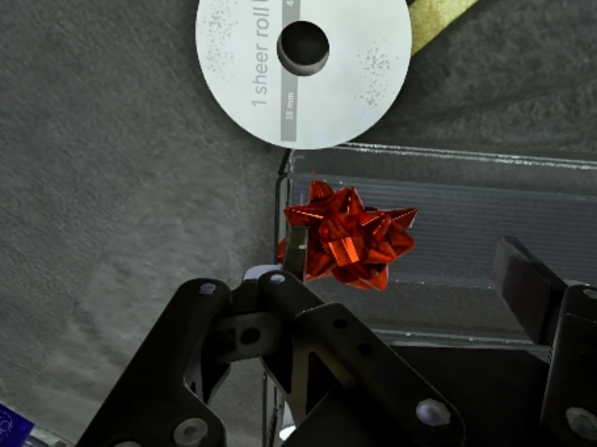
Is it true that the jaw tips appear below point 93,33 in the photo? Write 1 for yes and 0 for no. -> 1
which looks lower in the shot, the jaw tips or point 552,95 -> the jaw tips
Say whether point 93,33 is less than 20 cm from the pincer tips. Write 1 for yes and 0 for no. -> 1
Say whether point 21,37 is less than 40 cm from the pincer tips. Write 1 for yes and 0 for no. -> 1
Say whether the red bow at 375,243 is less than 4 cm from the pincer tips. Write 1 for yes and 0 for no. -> 1
